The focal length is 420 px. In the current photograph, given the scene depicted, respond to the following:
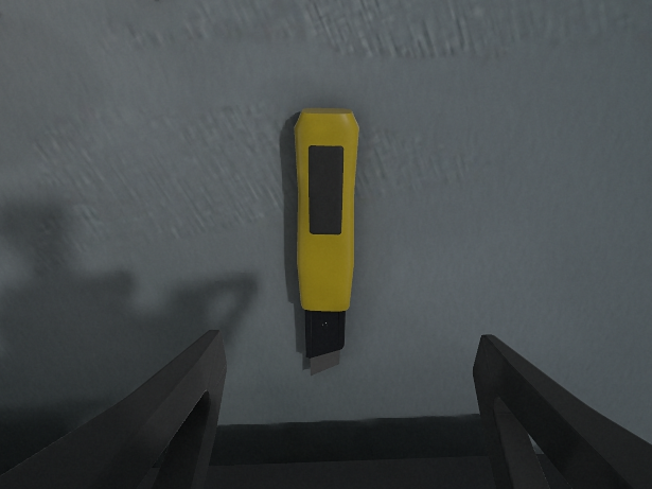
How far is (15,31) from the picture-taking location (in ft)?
0.603

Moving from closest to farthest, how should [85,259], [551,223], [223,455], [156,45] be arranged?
1. [156,45]
2. [551,223]
3. [85,259]
4. [223,455]

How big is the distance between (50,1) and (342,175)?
0.470 ft

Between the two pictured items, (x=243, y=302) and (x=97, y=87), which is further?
(x=243, y=302)

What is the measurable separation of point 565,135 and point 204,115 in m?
0.169

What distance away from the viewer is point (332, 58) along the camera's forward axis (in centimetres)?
18.4

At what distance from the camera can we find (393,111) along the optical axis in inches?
7.62

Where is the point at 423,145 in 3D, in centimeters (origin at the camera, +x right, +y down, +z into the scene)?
(4.7, -4.7, 20.1)

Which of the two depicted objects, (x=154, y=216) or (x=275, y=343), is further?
(x=275, y=343)

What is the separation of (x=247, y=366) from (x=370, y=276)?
0.104m

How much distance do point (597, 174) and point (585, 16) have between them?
72mm

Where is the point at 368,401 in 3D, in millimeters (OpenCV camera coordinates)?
(29, 106, 286)

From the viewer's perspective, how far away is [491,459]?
9.9 centimetres

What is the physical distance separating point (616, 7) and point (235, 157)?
0.175 meters

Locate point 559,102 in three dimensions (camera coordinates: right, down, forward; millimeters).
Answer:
(105, -64, 189)

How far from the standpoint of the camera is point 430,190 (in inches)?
8.32

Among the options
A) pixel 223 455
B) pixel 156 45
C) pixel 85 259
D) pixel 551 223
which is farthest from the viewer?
pixel 223 455

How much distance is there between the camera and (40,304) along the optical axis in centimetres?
25.7

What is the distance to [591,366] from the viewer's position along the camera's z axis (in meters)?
0.264

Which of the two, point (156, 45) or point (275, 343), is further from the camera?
point (275, 343)

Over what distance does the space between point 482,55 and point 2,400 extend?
0.371 meters

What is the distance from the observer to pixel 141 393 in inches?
3.02

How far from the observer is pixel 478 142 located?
7.83 inches
